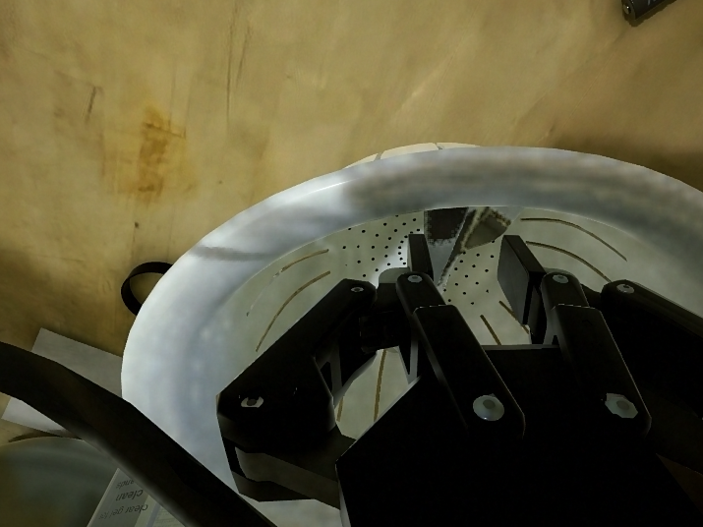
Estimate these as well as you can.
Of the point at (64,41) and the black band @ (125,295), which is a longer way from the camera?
black band @ (125,295)
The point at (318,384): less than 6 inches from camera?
Yes.
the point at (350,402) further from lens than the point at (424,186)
Yes.
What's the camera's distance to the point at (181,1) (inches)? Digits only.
8.6
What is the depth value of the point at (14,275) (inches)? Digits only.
13.4
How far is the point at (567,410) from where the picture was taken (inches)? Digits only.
3.1
